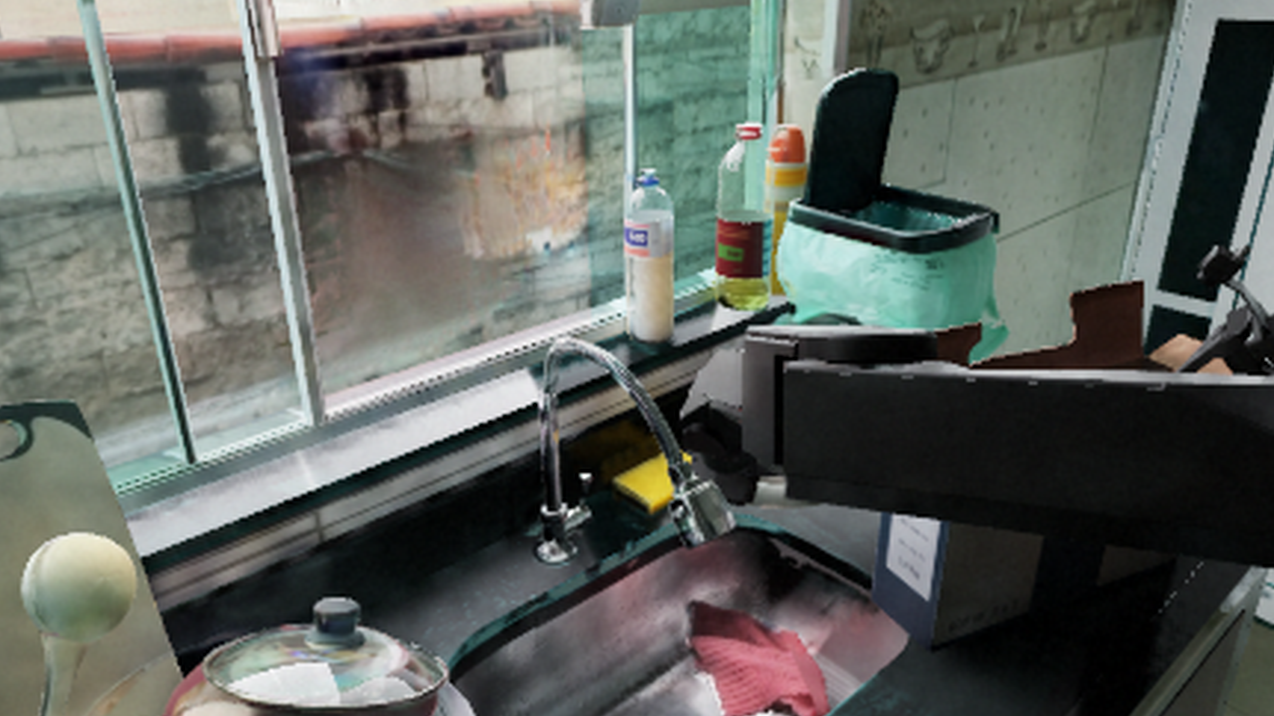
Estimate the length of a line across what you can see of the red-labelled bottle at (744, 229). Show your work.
True size ≈ 23.2 cm
Opposite edges: (744, 142), (744, 309)
Apparent size = 309 − 142 = 167 px
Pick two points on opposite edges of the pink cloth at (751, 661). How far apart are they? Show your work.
True size ≈ 13.5 cm
Opposite edges: (695, 661), (815, 661)
Apparent size = 815 − 695 = 120 px
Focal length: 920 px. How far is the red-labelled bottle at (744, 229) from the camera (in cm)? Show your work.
Distance from the camera = focal length × true size ÷ apparent size = 920 × 23.2 ÷ 167 = 127.8 cm
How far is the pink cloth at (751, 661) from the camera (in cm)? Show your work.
Distance from the camera = focal length × true size ÷ apparent size = 920 × 13.5 ÷ 120 = 103.5 cm
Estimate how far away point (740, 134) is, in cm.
124.3
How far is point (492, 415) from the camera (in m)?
1.043
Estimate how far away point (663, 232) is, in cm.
116.1
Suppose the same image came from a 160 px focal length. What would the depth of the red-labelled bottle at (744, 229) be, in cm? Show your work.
Distance from the camera = focal length × true size ÷ apparent size = 160 × 23.2 ÷ 167 = 22.2 cm
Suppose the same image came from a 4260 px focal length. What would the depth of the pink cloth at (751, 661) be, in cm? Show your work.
Distance from the camera = focal length × true size ÷ apparent size = 4260 × 13.5 ÷ 120 = 479.2 cm
